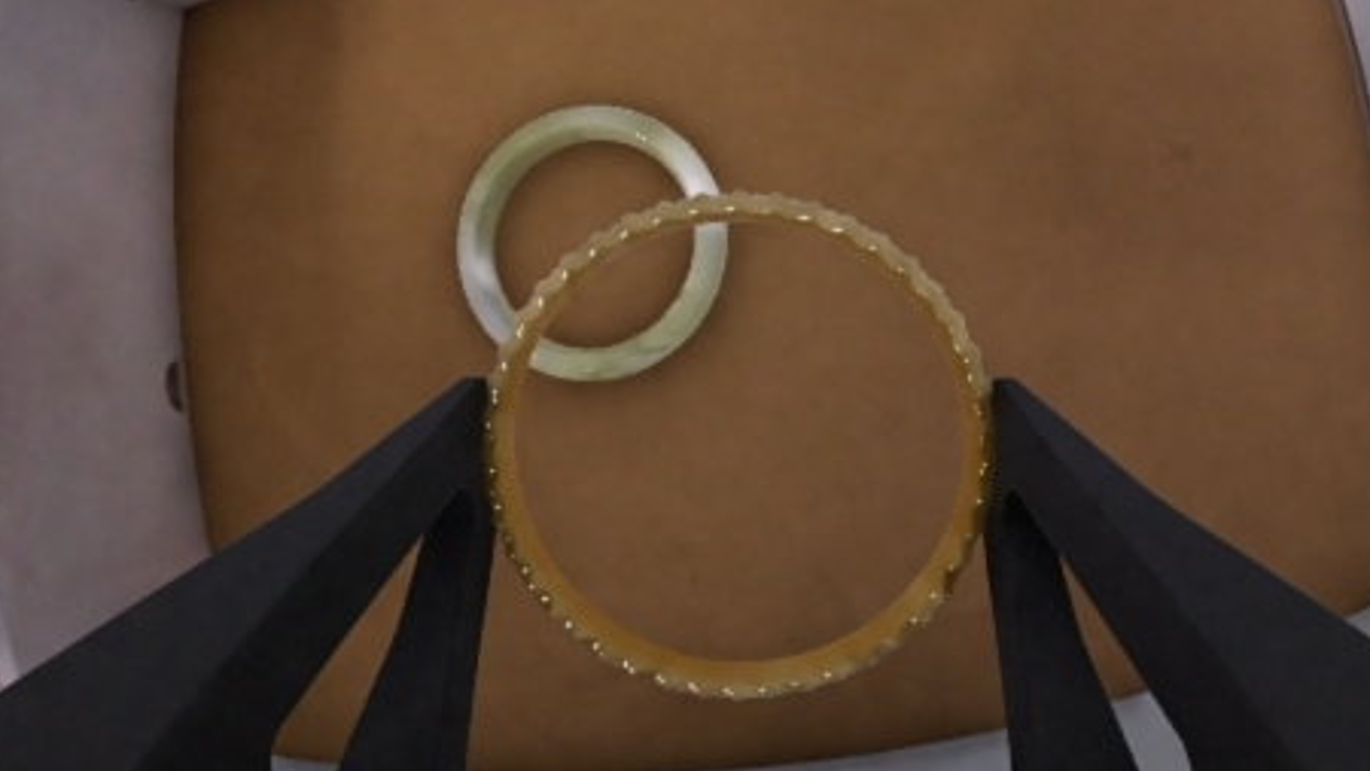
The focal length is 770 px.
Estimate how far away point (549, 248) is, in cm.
22.8
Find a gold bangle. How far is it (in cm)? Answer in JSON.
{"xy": [978, 440], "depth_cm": 9.6}
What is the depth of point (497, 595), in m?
0.225
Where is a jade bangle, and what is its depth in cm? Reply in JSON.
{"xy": [619, 123], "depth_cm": 21.2}
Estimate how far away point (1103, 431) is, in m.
0.224
